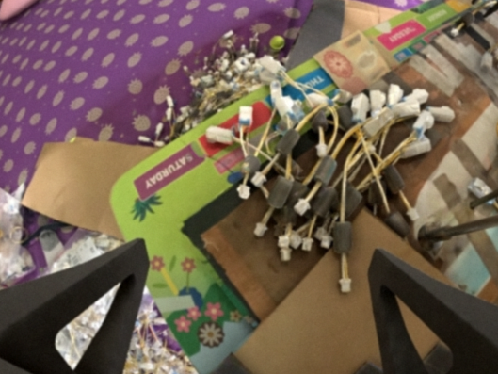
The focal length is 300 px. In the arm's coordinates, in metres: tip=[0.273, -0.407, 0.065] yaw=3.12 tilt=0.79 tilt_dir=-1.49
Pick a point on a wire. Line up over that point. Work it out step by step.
Wire: pixel (344, 242)
Where the gripper would land: (273, 266)
Error right in the picture ≈ 0.045 m
Error up in the picture ≈ 0.015 m
Picture right, in the arm's axes = (cos(yaw), sin(yaw)) = (cos(3.12), sin(3.12)) = (-1.000, 0.022)
Picture up, in the arm's axes = (-sin(yaw), cos(yaw)) = (-0.022, -1.000)
Move = error right * picture right + error up * picture up = 0.045 * (-1.000, 0.022) + 0.015 * (-0.022, -1.000) = (-0.045, -0.014) m
New position = tip + move = (0.273, -0.407) + (-0.045, -0.014) = (0.228, -0.421) m
Distance to move = sqrt((-0.045)^2 + (-0.014)^2) = 0.047 m
Lined up to begin with (within 0.02 m)? 0.047 >= 0.02, so no
